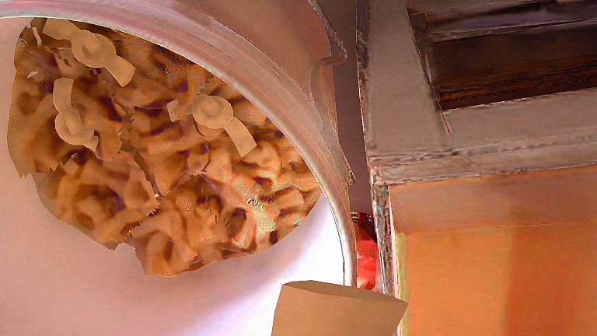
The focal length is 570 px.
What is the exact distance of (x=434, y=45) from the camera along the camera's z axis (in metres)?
0.403

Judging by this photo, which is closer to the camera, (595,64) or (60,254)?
(595,64)

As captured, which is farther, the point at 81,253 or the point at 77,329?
the point at 81,253

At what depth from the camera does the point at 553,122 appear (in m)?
0.192

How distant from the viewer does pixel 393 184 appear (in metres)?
0.162

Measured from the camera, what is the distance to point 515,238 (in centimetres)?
13.7

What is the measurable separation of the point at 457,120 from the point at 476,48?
7.85 inches

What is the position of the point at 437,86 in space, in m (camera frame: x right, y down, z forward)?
(0.090, -0.053, 0.368)

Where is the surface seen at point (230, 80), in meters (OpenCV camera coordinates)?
(-0.031, -0.039, 0.257)

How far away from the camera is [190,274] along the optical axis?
51.9 cm

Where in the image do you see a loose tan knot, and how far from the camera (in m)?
(64,127), 0.434 m

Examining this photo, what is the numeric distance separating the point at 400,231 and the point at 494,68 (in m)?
0.253

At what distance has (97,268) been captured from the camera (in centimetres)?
49.7

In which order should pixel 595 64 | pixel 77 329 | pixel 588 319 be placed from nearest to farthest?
pixel 588 319
pixel 595 64
pixel 77 329

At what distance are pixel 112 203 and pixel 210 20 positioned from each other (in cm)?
25.6

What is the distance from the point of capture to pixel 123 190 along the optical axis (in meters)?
0.486

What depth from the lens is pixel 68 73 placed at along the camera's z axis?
1.406ft

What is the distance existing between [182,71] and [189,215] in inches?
5.17
